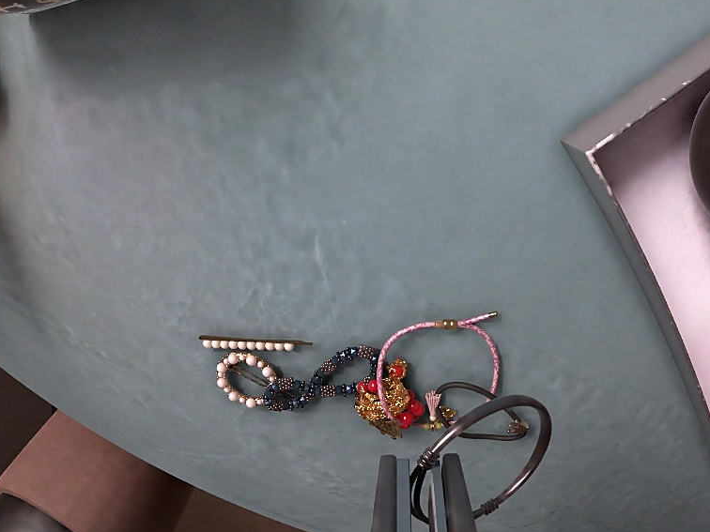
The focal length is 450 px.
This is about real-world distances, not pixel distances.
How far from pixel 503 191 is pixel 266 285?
0.13m

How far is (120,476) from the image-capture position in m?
0.33

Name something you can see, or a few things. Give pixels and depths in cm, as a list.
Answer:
- oval pearl hair clip (270,373): 24.4 cm
- gold beaded accessory (401,396): 23.3 cm
- dark bangle (497,405): 9.9 cm

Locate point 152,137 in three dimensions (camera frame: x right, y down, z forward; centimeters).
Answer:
(-10.5, -6.4, 20.6)

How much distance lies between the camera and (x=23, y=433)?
1.26 m

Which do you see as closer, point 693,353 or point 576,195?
point 576,195

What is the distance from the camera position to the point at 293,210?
0.21m

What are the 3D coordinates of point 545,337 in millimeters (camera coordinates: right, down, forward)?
(101, 39, 223)

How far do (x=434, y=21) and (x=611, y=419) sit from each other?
0.835ft

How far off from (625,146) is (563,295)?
0.268 feet

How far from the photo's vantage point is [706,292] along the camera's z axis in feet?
0.65

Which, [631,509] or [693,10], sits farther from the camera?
[631,509]

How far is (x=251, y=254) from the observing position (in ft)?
0.74

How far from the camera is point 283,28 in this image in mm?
178

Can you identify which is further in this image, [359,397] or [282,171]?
[359,397]

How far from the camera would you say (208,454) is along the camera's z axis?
295 millimetres

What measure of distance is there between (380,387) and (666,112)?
0.20 meters

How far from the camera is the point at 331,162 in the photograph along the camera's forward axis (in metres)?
0.20
